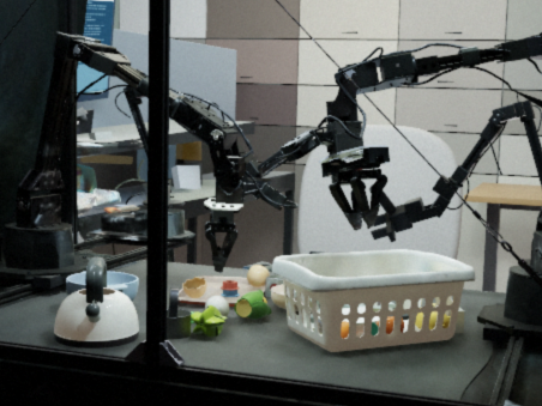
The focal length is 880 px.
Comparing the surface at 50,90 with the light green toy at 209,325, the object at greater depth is the surface at 50,90.
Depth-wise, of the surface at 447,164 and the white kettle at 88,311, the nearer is the white kettle at 88,311.
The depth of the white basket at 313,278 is 1.24 metres.
